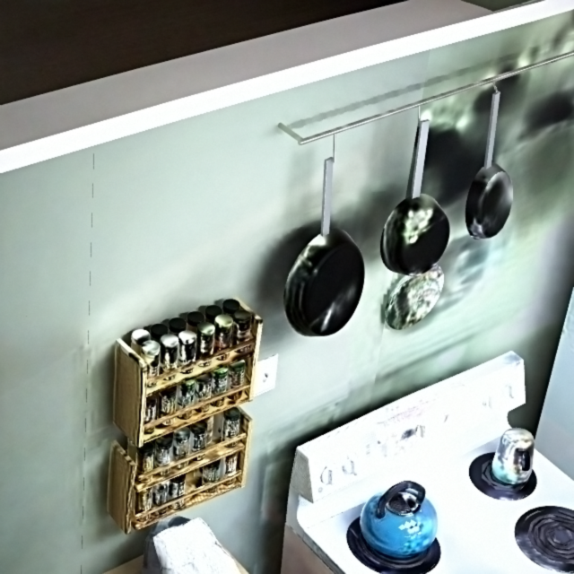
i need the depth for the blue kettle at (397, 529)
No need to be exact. 3.6 m
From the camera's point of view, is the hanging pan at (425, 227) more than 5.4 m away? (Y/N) N
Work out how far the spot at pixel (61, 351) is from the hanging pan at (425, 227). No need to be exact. 0.9 m
